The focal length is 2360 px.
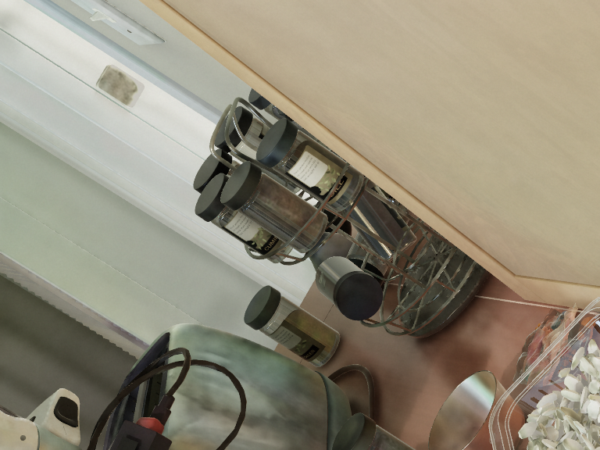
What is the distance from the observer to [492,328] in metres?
2.029

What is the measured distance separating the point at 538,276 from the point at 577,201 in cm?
27.8

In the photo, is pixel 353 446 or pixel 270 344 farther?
pixel 270 344

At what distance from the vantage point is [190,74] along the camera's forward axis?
94.37 inches

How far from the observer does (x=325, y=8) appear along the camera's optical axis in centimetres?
158.2

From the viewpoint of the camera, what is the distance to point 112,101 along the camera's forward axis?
3269mm

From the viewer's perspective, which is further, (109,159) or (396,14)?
(109,159)

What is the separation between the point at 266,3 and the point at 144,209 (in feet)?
5.577

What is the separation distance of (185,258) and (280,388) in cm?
151.4

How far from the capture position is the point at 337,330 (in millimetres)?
2312

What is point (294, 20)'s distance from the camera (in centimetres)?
165.6

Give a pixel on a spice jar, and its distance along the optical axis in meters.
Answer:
(273,311), 2.255 meters

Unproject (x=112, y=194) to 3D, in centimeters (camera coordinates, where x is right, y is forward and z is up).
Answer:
(-28.3, 355.6, 4.7)

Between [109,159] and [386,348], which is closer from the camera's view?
[386,348]

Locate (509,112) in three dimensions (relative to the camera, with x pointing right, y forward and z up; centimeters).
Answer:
(13.7, 154.0, 7.4)

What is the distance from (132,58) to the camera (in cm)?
245.1

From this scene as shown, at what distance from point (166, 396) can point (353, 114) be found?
0.856ft

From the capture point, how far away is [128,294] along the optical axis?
356.9 centimetres
